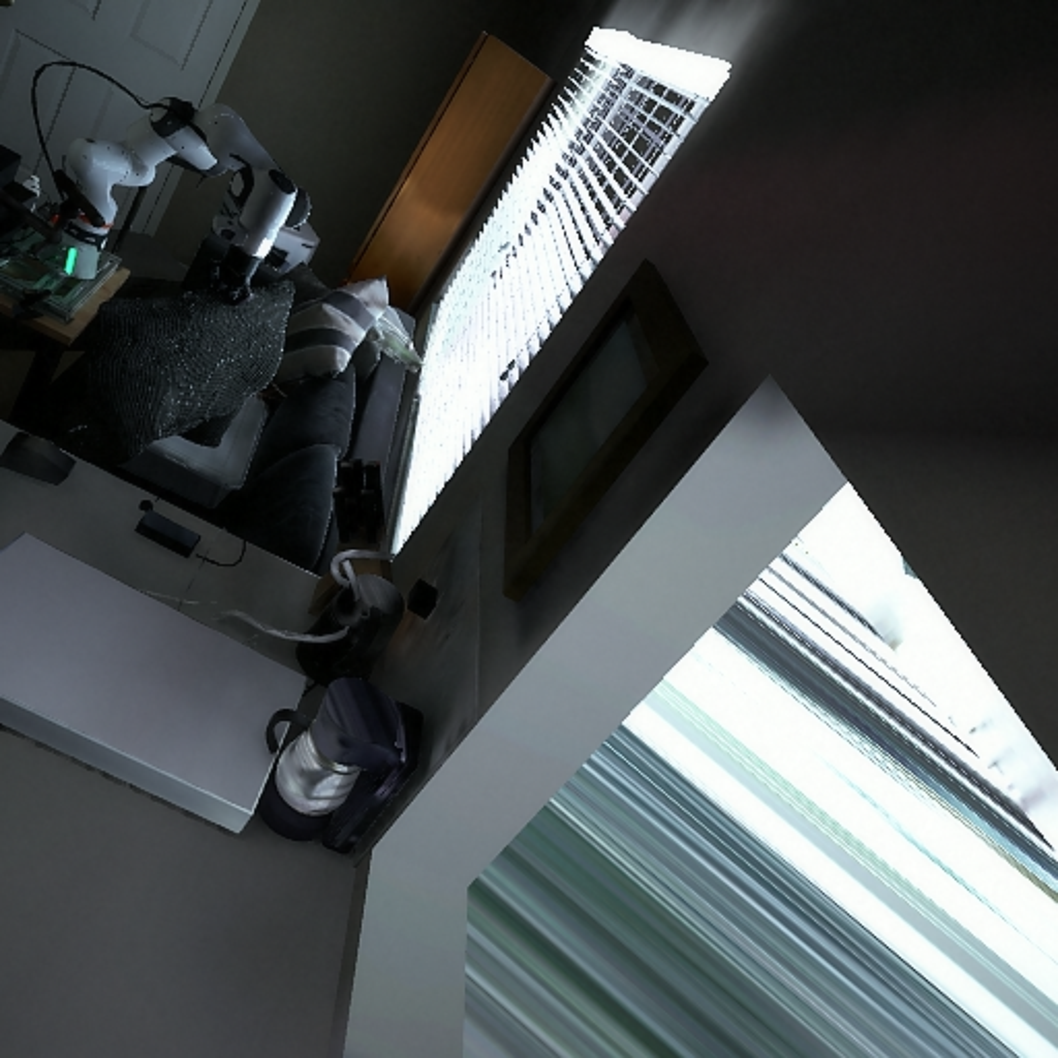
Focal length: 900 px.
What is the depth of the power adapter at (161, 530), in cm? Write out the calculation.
Real span ≈ 10.7 cm
Edges: (140, 519), (194, 547)
Span in the image = √((194 − 140)² + (547 − 519)²) = 61 px
Depth = focal length × real span ÷ span in the image = 900 × 10.7 ÷ 61 = 157.9 cm
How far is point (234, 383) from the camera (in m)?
2.370
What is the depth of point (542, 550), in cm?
125.6
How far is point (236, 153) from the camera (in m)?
2.172
